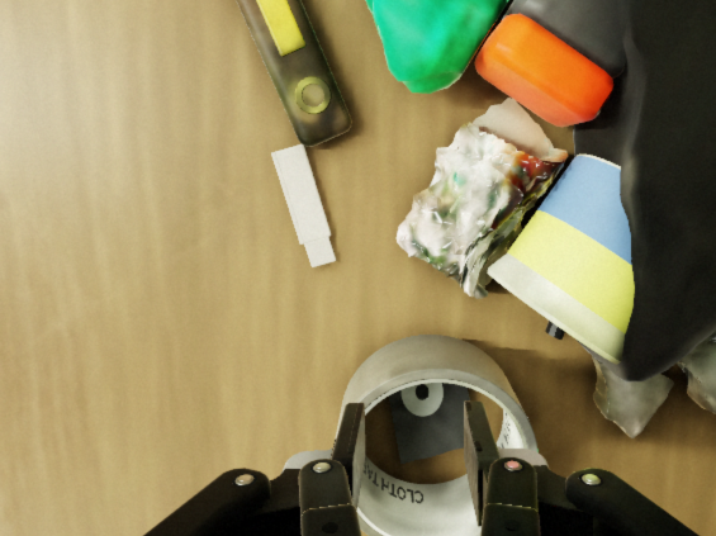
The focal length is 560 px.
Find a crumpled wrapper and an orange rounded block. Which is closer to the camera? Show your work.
Crumpled wrapper: at (461, 243), depth ~ 24.6 cm
Orange rounded block: at (567, 20), depth ~ 20.0 cm
Depths: 20.0 < 24.6
Answer: orange rounded block
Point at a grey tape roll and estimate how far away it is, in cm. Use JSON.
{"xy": [435, 359], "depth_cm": 24.1}
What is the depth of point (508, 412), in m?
0.234
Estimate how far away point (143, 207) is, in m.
0.261
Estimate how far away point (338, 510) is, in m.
0.119
